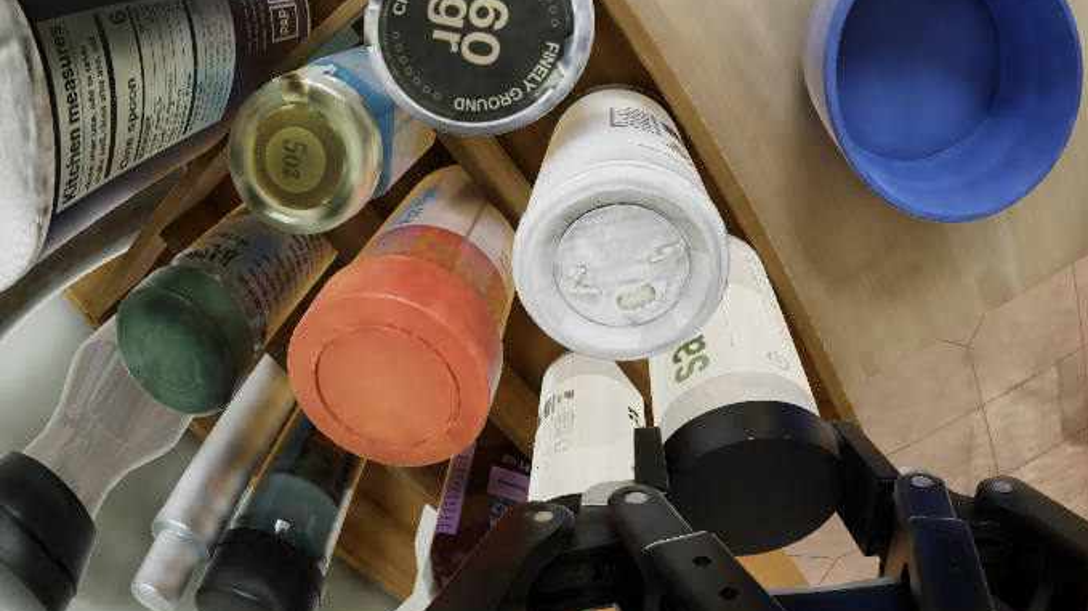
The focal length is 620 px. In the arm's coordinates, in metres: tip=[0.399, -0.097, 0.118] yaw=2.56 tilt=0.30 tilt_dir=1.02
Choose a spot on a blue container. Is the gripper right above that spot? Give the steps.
Blue container: at (928, 87)
Spot straight below the gripper: (714, 350)
Offset right in the image ≈ 0.097 m
Offset up in the image ≈ 0.088 m
Image right, in the arm's axes = (cos(yaw), sin(yaw)) = (cos(2.56), sin(2.56)) = (-0.836, 0.549)
Image up, in the arm's axes = (-sin(yaw), cos(yaw)) = (-0.549, -0.836)
Move = offset right · image right + offset up · image up = 0.097 · (-0.836, 0.549) + 0.088 · (-0.549, -0.836) = (-0.129, -0.020) m
Target = tip + move = (0.399, -0.097) + (-0.129, -0.020) = (0.270, -0.117) m
Distance to move = √((-0.129)² + (-0.020)²) = 0.131 m
Lined up (within 0.02 m)? 0.131 ≥ 0.02, so no
